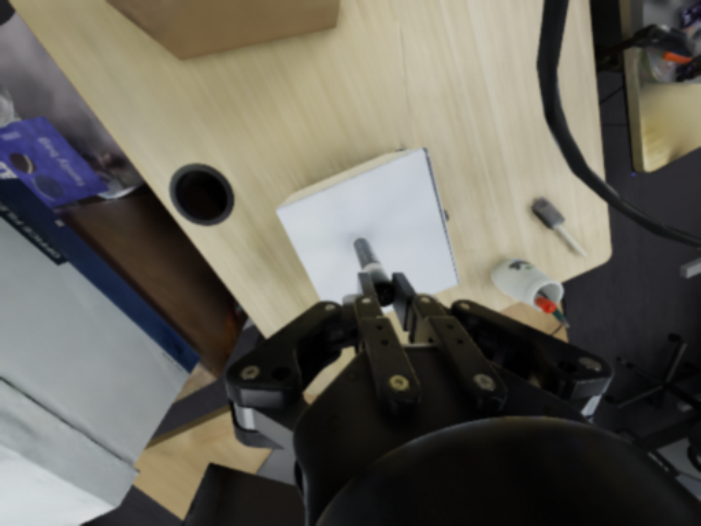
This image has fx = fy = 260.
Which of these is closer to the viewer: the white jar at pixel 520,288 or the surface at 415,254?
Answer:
The surface at 415,254 is closer to the camera.
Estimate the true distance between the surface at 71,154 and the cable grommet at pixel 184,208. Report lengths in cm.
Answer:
They're about 41.2 cm apart.
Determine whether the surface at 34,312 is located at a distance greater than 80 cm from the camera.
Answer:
no
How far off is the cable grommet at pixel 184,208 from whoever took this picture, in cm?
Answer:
Approximately 40.6 cm.
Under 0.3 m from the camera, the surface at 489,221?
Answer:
no
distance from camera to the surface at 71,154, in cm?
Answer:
56.7 cm, roughly.
